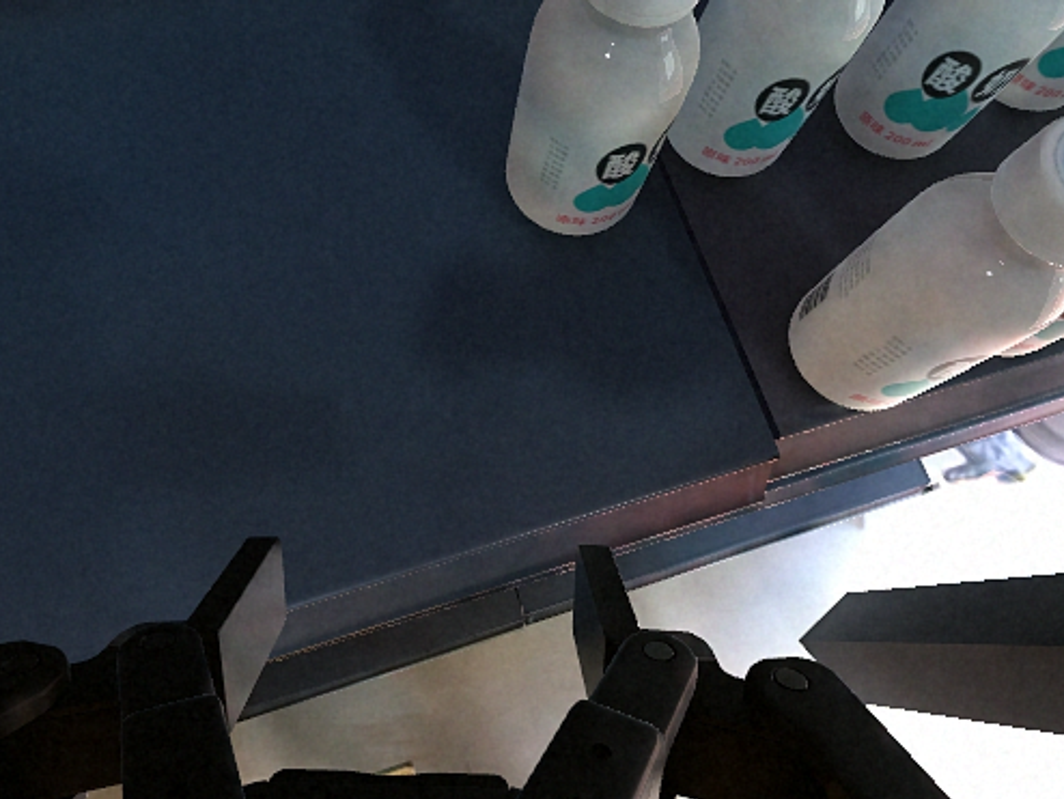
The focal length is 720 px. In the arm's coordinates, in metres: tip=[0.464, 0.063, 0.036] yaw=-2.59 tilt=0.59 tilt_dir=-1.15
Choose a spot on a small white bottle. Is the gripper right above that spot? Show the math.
Small white bottle: at (929, 326)
Where the gripper would land: (423, 595)
Error right in the image: about 0.158 m
Error up in the image: about 0.086 m
Image right, in the arm's axes = (cos(yaw), sin(yaw)) = (cos(-2.59), sin(-2.59)) = (-0.852, -0.524)
Image up, in the arm's axes = (-sin(yaw), cos(yaw)) = (0.524, -0.852)
Move = error right * image right + error up * image up = 0.158 * (-0.852, -0.524) + 0.086 * (0.524, -0.852) = (-0.090, -0.156) m
New position = tip + move = (0.464, 0.063) + (-0.090, -0.156) = (0.374, -0.093) m
Distance to move = sqrt((-0.090)^2 + (-0.156)^2) = 0.180 m
Lined up (within 0.02 m)? 0.180 >= 0.02, so no
